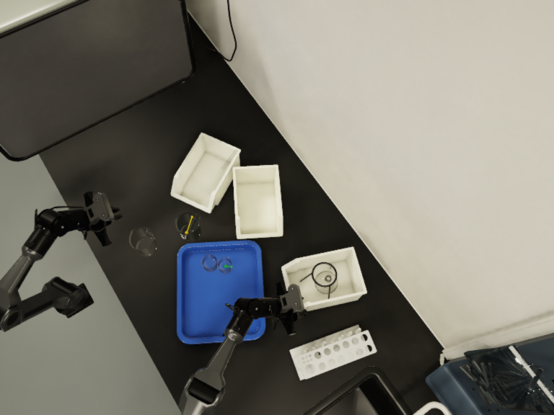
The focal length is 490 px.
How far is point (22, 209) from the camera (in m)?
2.520
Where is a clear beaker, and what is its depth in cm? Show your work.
Position in the image: (145, 238)
Edges: (132, 247), (153, 237)
Apparent span = √((153 - 132)² + (247 - 237)²) = 23 px
Actual span ≈ 7.6 cm
Distance from the camera = focal length × actual span / apparent span = 490 × 7.6 / 23 = 161.9 cm
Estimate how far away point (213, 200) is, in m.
1.668
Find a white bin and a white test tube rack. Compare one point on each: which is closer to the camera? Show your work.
White bin: pixel (249, 193), depth ≈ 178.4 cm
White test tube rack: pixel (302, 356), depth ≈ 148.9 cm
Depths: 148.9 < 178.4
Closer to the camera: white test tube rack
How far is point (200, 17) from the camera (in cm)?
201.4
